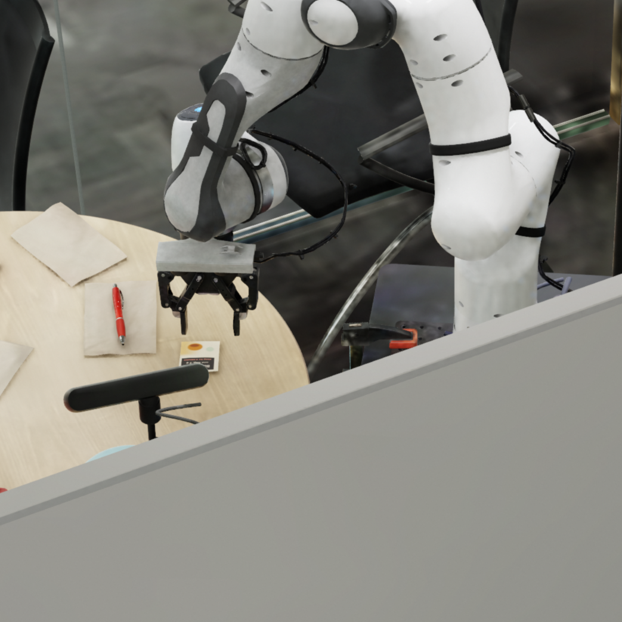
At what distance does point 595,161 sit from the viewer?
579.3cm

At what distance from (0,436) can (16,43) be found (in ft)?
2.601

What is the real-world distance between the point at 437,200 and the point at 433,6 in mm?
258

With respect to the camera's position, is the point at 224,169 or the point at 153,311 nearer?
the point at 224,169

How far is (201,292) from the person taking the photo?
13.601ft

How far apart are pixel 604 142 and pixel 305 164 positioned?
99.8 centimetres

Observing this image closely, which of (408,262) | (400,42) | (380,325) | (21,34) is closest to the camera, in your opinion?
(400,42)

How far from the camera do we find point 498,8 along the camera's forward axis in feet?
16.350

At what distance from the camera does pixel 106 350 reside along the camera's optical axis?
4.289 metres

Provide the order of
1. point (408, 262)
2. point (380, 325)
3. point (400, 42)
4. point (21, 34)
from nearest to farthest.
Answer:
point (400, 42)
point (380, 325)
point (21, 34)
point (408, 262)

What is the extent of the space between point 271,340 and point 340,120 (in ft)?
2.978

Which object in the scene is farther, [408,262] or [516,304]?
[408,262]

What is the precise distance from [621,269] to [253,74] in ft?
1.919

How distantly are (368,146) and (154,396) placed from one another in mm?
1456

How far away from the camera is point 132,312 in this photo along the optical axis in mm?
4357

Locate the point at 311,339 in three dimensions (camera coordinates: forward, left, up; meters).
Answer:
(5.409, 0.000, -0.051)

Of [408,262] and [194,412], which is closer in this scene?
[194,412]

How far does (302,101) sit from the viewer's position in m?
5.174

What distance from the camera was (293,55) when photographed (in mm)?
3779

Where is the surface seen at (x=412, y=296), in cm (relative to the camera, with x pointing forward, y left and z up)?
(428.0, -14.7, 2.1)

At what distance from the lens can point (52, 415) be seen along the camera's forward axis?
419.1cm

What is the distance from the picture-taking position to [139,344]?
4302 millimetres

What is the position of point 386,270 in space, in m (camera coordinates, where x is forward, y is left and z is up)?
(4.328, -0.111, 0.059)
